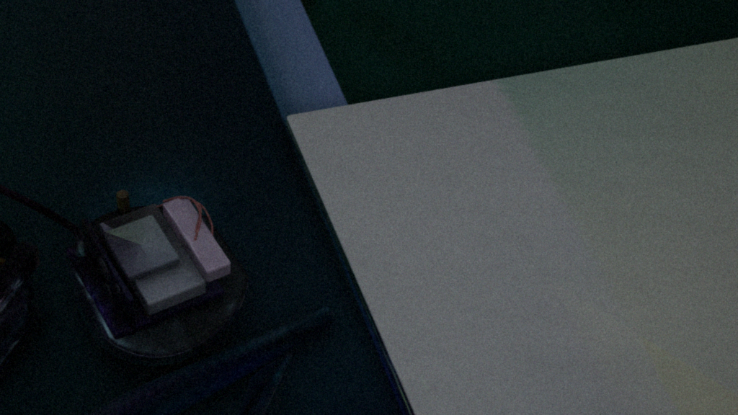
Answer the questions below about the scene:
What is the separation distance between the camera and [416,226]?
0.770 meters

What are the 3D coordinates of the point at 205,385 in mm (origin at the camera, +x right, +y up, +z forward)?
(-79, -86, 663)

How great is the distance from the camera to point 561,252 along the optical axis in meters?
0.765

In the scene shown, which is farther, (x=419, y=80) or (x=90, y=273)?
(x=419, y=80)

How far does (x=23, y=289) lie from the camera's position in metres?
0.692

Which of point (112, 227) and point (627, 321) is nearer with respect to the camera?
point (112, 227)

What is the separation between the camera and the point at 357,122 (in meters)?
0.821

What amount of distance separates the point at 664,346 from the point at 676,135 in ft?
0.533

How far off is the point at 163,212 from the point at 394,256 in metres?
0.135

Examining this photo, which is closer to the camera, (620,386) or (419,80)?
(620,386)

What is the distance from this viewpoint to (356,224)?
0.767m

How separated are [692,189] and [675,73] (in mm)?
101

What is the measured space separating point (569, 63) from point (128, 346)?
1.223 feet

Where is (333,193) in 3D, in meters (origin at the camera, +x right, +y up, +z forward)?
(-0.020, 0.008, 0.782)

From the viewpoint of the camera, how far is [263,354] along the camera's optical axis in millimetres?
694

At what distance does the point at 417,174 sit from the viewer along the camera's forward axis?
0.796 meters

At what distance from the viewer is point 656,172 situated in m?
0.812
